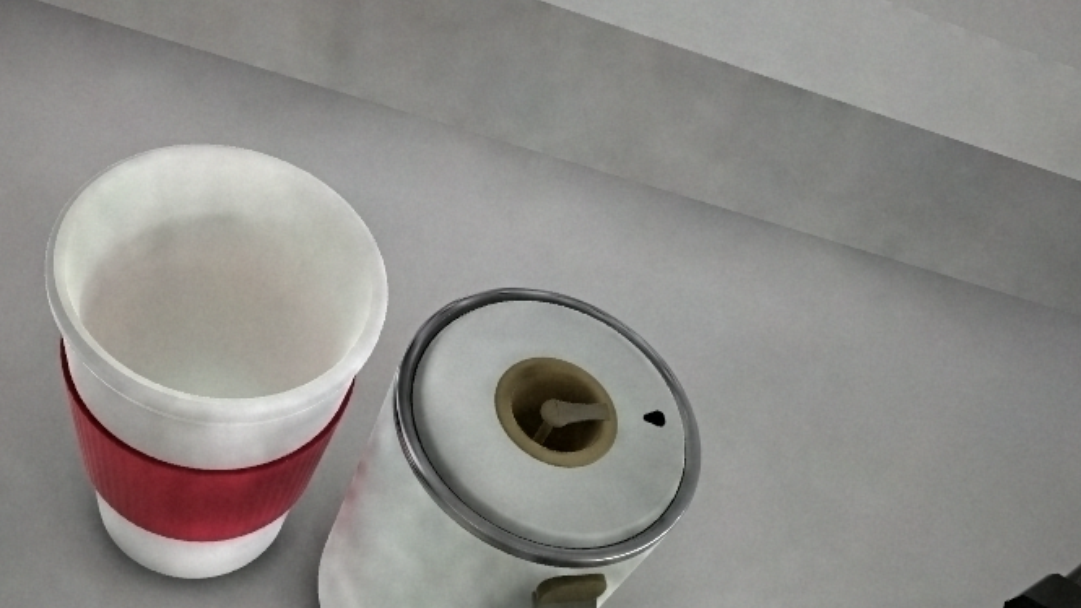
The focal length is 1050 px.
The span of the white travel cup near <275, 290> from edge to edge is 91 millimeters.
In camera coordinates, the white travel cup near <275, 290> has a depth of 345 millimeters.
